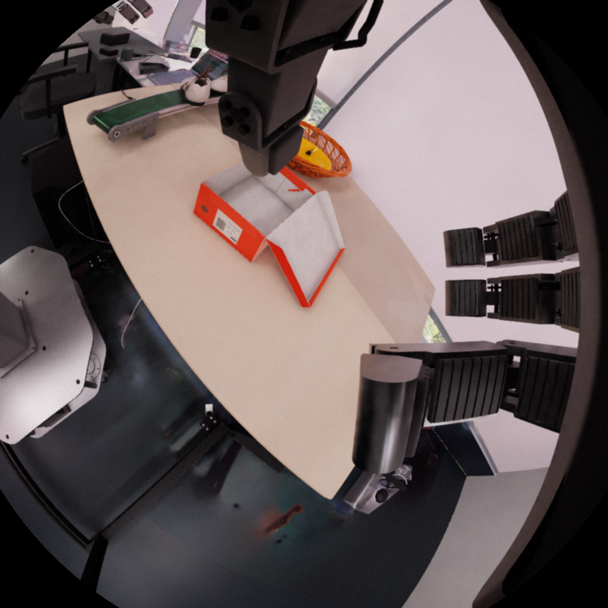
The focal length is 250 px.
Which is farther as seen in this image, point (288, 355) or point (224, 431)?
point (224, 431)

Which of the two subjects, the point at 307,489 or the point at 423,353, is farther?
the point at 307,489

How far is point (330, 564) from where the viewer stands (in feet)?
2.73

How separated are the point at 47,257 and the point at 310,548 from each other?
1721 millimetres

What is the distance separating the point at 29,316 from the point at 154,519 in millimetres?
904

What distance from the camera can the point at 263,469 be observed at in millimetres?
946

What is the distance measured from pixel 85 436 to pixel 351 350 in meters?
1.07

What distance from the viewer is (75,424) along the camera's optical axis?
1.928 feet

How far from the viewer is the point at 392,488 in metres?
1.13

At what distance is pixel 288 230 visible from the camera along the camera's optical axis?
1.446ft

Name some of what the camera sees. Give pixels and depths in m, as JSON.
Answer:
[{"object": "green conveyor belt", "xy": [104, 119], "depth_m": 0.296}, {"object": "orange wicker basket", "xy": [310, 168], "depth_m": 0.591}]

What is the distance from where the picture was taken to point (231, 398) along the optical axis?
34.9cm

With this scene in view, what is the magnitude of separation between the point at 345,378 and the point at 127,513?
0.94 metres

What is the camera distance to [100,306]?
81.7 centimetres

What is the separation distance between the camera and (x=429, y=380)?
2.55 inches

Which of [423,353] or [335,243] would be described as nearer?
[423,353]

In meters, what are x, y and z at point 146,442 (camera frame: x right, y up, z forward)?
(-0.639, -0.559, 0.739)

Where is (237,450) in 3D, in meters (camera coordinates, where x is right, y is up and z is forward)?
(-0.294, -0.650, 0.928)
